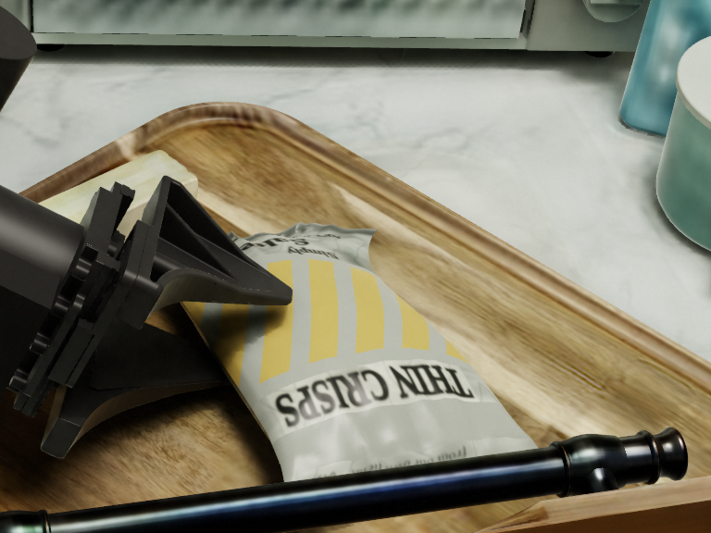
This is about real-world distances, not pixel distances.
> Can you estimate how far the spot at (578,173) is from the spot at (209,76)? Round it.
22 cm
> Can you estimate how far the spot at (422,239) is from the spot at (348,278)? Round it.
9 cm
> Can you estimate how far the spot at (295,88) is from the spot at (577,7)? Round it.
17 cm
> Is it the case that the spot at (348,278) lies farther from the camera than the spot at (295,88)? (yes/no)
no
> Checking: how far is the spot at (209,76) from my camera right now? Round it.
106 cm
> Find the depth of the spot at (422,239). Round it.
95 cm
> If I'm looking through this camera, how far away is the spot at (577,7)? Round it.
107 cm
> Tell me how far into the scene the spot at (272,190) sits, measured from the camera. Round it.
97 cm
